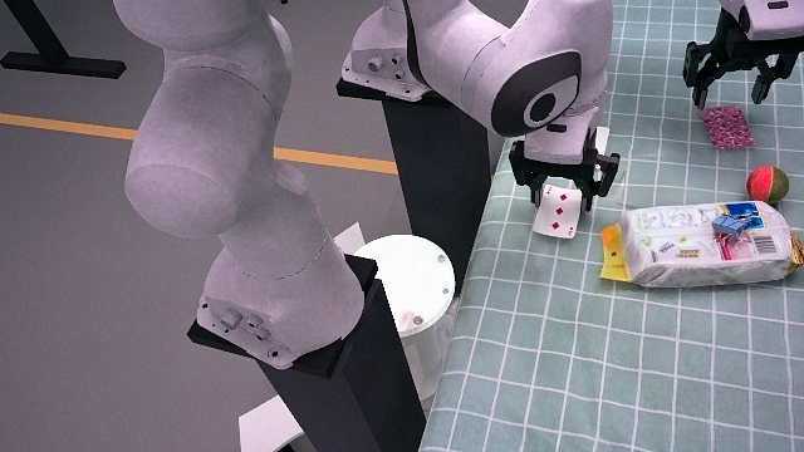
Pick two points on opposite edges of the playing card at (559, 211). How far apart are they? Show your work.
Actual span: about 5.4 cm
Edge pixels: (538, 207), (579, 215)
Span in pixels = sqrt((579 - 538)^2 + (215 - 207)^2) = 42 px
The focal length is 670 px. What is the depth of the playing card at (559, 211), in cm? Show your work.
Depth = focal length * actual span / span in pixels = 670 * 5.4 / 42 = 86.1 cm
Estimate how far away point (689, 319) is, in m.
0.801
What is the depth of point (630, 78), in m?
1.076
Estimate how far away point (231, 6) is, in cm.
49.4
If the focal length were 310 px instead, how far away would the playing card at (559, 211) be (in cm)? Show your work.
Depth = focal length * actual span / span in pixels = 310 * 5.4 / 42 = 39.9 cm
